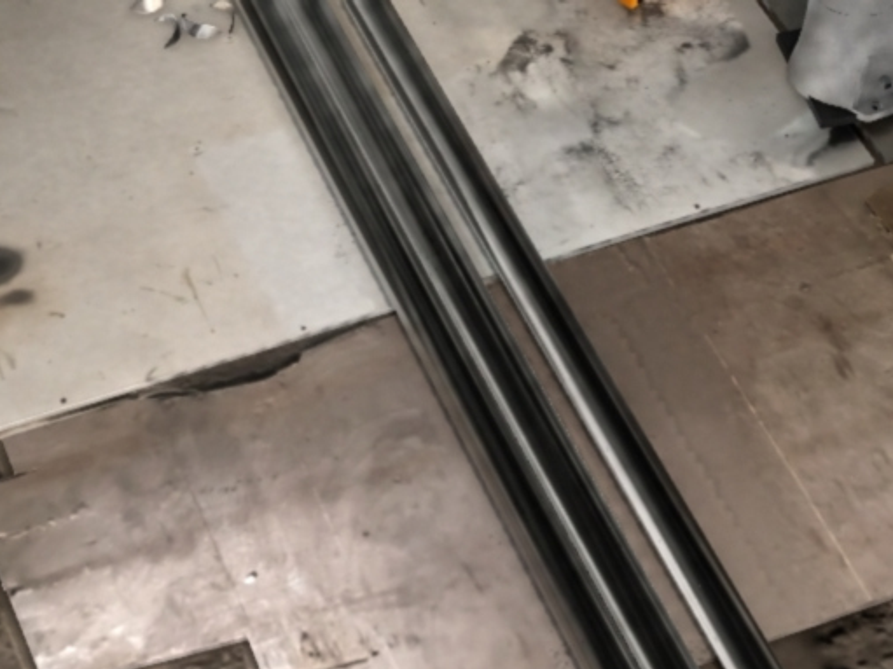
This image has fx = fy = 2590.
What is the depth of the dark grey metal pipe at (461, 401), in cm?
286.6
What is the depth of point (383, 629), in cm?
276.2
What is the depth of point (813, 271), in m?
3.08
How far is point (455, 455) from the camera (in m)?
2.91
